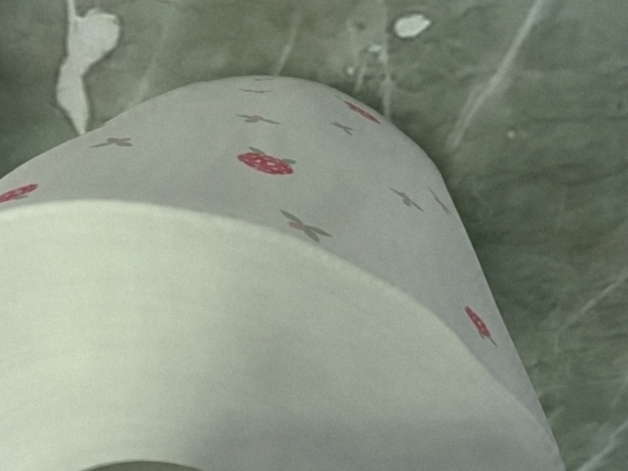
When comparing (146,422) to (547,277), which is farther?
(547,277)

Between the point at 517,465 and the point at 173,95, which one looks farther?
the point at 173,95

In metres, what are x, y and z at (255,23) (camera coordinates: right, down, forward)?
(-0.014, -0.052, 0.187)

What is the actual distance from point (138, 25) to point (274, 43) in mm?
34

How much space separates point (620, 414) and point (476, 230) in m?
0.072

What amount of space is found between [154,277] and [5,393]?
0.081 ft

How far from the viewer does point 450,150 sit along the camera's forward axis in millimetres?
195

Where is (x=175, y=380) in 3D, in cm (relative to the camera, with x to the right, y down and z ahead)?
(-1.7, 1.7, 9.0)

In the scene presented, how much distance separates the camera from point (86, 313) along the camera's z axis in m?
0.088

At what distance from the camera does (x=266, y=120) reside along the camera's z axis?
0.124 m

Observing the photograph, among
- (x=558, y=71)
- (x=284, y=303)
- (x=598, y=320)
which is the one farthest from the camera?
(x=598, y=320)

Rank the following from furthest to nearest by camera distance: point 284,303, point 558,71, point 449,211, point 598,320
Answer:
point 598,320 > point 558,71 > point 449,211 > point 284,303

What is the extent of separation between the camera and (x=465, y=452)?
0.091 meters

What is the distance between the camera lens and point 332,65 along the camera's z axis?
189 mm

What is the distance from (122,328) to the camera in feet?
0.289

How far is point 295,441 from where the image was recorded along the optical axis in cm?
9.1

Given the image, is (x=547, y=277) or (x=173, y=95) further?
(x=547, y=277)

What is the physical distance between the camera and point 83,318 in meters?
0.088

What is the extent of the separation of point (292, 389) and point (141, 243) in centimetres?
2.5

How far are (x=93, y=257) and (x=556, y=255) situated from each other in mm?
148

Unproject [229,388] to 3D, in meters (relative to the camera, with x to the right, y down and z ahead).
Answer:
(-0.010, 0.018, 0.089)

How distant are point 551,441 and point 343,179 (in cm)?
4.7

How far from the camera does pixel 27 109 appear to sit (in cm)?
19.6
